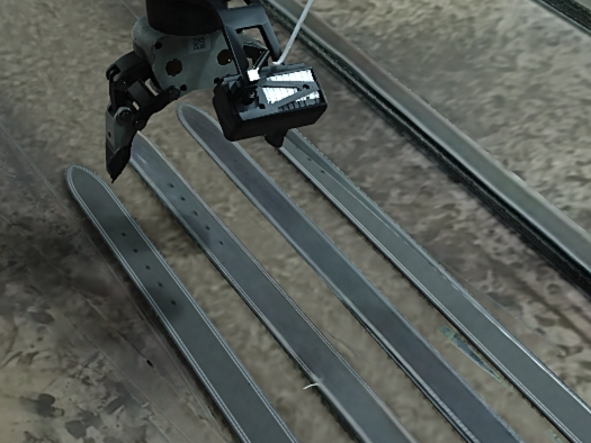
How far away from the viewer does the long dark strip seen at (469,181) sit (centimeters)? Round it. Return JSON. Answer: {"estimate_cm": 94}
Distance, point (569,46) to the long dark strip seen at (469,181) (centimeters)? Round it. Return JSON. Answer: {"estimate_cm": 36}
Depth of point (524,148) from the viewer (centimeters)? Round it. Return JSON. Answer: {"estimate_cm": 100}
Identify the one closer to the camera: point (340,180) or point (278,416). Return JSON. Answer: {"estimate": "point (278,416)"}
